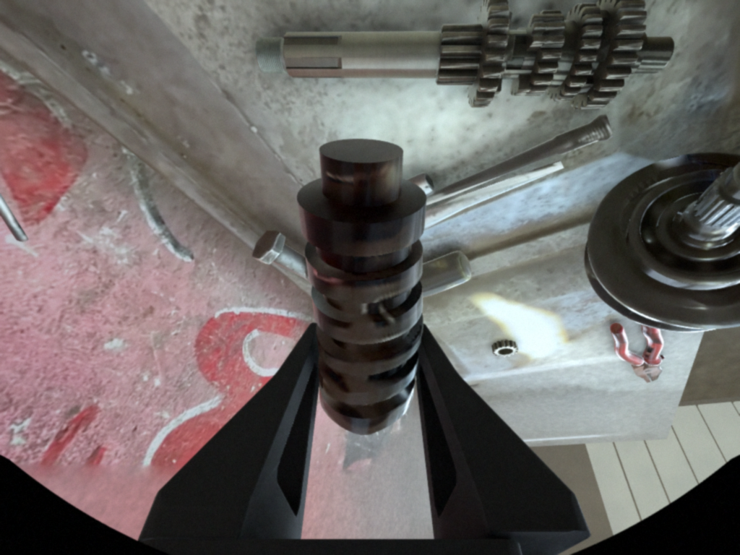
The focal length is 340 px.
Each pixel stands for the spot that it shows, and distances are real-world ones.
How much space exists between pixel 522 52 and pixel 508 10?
0.020 m

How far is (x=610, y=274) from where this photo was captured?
0.238 metres

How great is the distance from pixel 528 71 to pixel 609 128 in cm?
6.9

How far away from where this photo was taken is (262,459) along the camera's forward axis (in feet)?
0.243

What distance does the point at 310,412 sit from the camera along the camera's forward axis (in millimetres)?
122

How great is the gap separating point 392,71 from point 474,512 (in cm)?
19.1

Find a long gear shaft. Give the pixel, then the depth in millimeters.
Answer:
(553, 57), 161 millimeters

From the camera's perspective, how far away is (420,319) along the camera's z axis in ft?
0.412

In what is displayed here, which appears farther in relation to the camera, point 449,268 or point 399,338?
point 449,268

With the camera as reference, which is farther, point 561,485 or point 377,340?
point 377,340

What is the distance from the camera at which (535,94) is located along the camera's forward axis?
7.15 inches

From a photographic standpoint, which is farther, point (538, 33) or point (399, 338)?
point (538, 33)

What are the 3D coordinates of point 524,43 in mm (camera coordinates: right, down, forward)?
(76, -115, 168)

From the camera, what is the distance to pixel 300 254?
326 millimetres

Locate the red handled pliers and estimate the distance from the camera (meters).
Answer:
(652, 335), 0.425 meters

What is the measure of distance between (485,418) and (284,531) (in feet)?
0.204

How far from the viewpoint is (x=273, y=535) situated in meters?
0.082

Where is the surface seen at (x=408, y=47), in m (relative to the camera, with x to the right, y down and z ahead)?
(0.019, -0.116, 0.171)

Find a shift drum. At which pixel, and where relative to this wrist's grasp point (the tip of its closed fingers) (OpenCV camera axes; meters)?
(375, 293), offset (0.002, -0.018, -0.045)

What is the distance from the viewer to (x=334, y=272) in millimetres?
95
